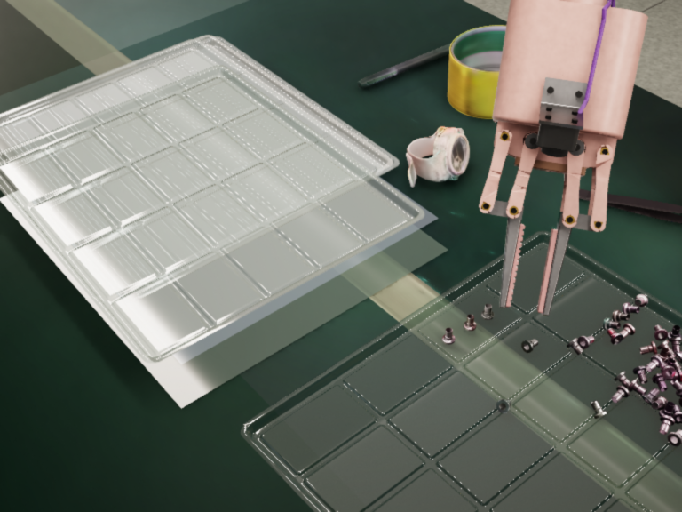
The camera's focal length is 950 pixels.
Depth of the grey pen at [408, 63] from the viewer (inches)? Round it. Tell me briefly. Roughly 38 inches from the viewpoint.
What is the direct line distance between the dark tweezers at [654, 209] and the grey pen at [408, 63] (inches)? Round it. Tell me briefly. Somewhere around 12 inches.
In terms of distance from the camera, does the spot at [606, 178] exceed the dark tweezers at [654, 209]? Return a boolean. false
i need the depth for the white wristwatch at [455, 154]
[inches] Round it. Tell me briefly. 32 inches or so.
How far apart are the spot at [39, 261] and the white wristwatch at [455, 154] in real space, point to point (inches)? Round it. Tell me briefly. Around 14 inches, point to point.
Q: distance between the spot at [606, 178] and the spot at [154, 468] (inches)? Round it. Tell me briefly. roughly 14 inches
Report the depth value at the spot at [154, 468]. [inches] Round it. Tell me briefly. Roughly 24 inches.
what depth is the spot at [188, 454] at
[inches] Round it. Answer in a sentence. The camera is 24 inches from the spot at [188, 454].
